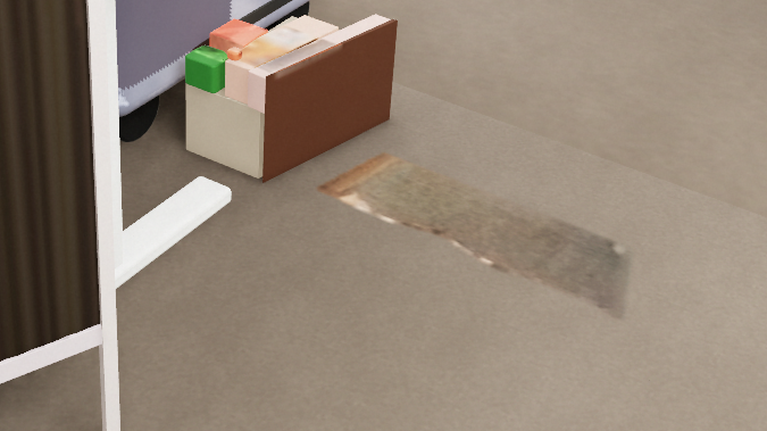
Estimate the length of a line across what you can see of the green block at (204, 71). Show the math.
Actual size: about 7.9 cm
Opposite edges: (202, 89), (208, 45)
Size in the image = sqrt((208 - 202)^2 + (89 - 45)^2) = 44 px
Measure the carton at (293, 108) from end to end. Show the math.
Actual size: about 39.9 cm
Opposite edges: (186, 148), (393, 71)
Size in the image = sqrt((393 - 186)^2 + (148 - 71)^2) = 221 px
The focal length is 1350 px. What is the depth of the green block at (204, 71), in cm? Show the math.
Depth = focal length * actual size / size in the image = 1350 * 7.9 / 44 = 242.4 cm
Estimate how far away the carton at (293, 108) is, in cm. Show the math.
Depth = focal length * actual size / size in the image = 1350 * 39.9 / 221 = 243.7 cm
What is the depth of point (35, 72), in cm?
144.5
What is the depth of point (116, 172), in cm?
197.5
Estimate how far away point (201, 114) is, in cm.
235.1
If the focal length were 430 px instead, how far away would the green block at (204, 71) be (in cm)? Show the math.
Depth = focal length * actual size / size in the image = 430 * 7.9 / 44 = 77.2 cm
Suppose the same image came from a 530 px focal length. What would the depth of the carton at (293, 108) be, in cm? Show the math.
Depth = focal length * actual size / size in the image = 530 * 39.9 / 221 = 95.7 cm
